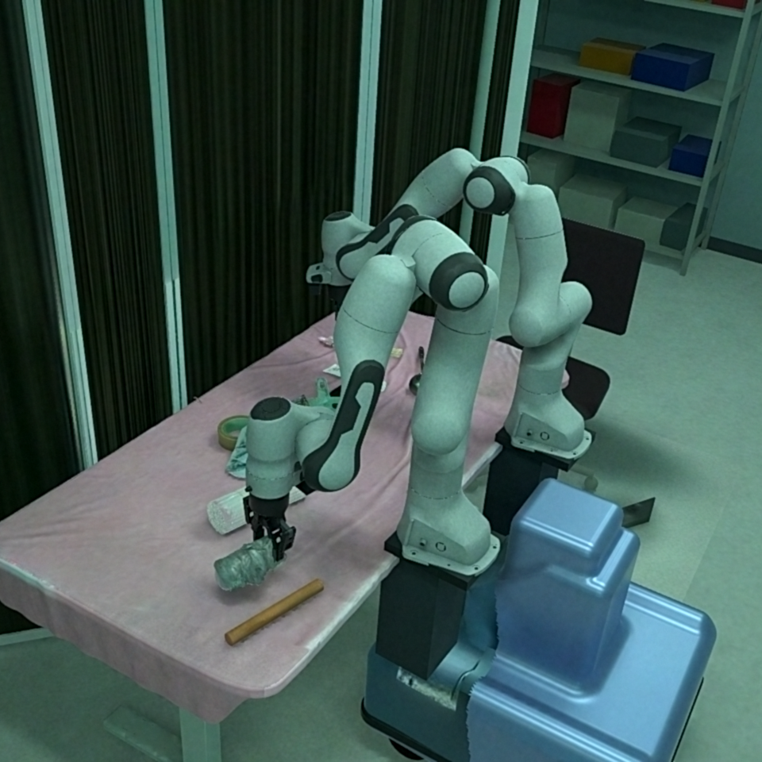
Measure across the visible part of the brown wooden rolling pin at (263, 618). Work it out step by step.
True size ≈ 21.9 cm
Edge pixels: (226, 641), (322, 583)
Size in pixels = √((322 − 226)² + (641 − 583)²) = 112 px
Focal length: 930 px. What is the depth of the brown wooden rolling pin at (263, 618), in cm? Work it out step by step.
Depth = focal length × true size ÷ size in pixels = 930 × 21.9 ÷ 112 = 181.8 cm
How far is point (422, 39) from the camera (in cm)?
293.2
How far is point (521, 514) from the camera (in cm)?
206.8
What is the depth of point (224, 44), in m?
2.556
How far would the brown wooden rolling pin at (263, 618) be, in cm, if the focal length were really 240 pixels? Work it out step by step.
Depth = focal length × true size ÷ size in pixels = 240 × 21.9 ÷ 112 = 46.9 cm
